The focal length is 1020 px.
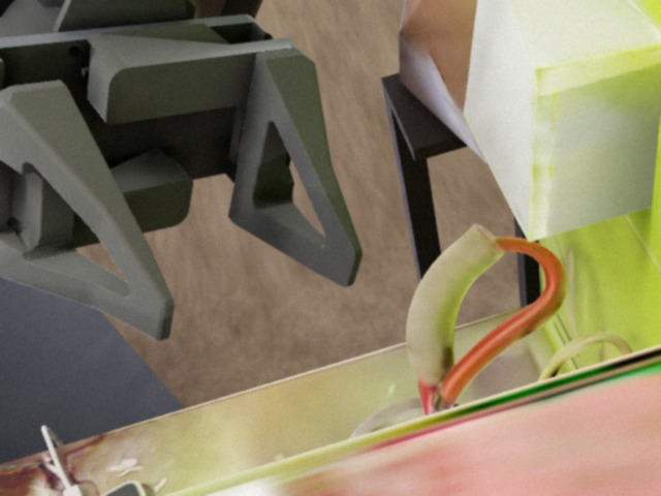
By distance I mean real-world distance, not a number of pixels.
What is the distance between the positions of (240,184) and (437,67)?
304mm

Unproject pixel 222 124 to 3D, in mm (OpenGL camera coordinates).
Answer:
(-40, 46, -376)

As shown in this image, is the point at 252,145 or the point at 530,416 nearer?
the point at 530,416

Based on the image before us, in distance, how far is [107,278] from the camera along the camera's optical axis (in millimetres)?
297

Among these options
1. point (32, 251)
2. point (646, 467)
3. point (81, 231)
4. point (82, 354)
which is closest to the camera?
point (646, 467)

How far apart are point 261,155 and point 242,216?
2.9 centimetres

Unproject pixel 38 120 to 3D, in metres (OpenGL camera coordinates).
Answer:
(-0.082, 0.036, -0.284)

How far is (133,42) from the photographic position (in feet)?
1.063

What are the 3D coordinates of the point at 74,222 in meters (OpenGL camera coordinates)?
(-0.085, 0.008, -0.336)

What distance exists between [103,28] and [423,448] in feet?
0.616

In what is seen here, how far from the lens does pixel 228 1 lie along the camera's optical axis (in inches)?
25.75

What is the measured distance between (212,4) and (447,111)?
18.2 centimetres

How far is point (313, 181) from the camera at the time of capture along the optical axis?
0.318 metres

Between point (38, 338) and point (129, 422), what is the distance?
0.689 ft

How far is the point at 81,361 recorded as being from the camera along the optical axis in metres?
1.329

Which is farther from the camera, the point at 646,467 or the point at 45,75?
the point at 45,75

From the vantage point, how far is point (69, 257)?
31.3cm

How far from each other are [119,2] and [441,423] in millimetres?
185

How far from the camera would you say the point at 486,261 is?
0.498m

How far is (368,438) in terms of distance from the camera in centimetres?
21.2

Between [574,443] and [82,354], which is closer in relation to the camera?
[574,443]

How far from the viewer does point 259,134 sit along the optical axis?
343mm

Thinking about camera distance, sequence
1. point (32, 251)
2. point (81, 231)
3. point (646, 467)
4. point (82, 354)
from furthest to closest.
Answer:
1. point (82, 354)
2. point (81, 231)
3. point (32, 251)
4. point (646, 467)
